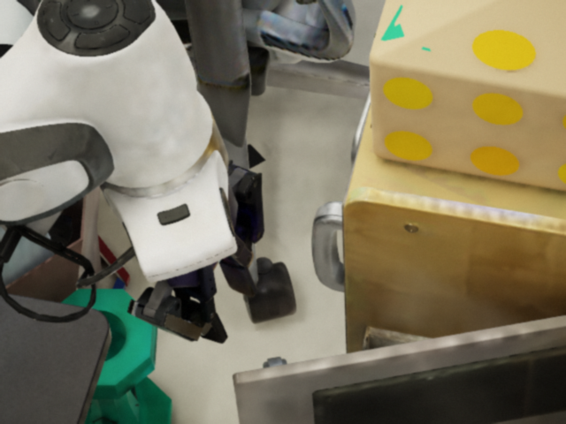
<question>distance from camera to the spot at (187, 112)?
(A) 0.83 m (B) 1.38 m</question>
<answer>B</answer>
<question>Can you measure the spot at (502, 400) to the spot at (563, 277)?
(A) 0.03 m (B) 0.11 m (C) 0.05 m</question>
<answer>B</answer>
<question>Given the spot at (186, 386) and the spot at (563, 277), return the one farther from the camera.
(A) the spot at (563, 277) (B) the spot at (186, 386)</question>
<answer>B</answer>
